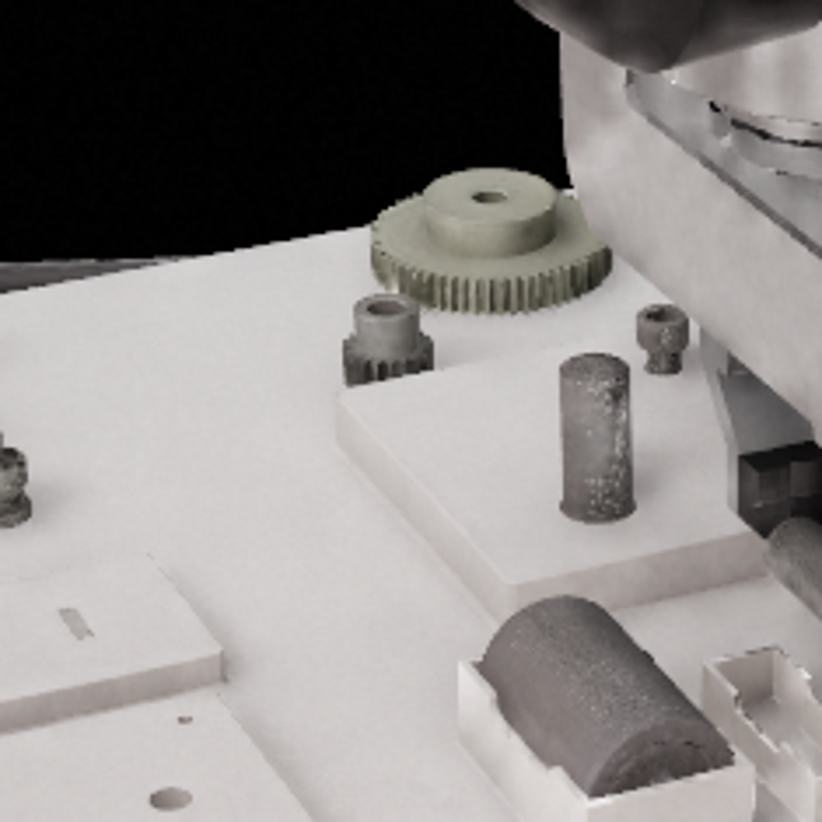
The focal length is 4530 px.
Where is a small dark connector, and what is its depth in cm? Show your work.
Pixel: (12, 508)
Edge pixels: (0, 431), (0, 528)
Size in pixels = 528 − 431 = 97 px
Real size ≈ 2.3 cm
Distance from the camera = focal length × real size ÷ size in pixels = 4530 × 2.3 ÷ 97 = 107.4 cm
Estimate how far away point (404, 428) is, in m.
1.068
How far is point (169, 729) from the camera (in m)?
0.957
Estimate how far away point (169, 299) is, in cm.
115.9
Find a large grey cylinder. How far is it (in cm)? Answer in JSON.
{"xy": [561, 648], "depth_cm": 94.2}
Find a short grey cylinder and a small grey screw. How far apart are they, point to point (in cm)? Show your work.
Short grey cylinder: pixel (596, 449), depth ≈ 101.9 cm
Small grey screw: pixel (666, 355), depth ≈ 109.2 cm
Offset across the image ≈ 3.0 cm
Depth offset = 109.2 − 101.9 = 7.3 cm
Total distance = √(offset across the image² + depth offset²) = √(3.0² + 7.3²) = 7.9 cm
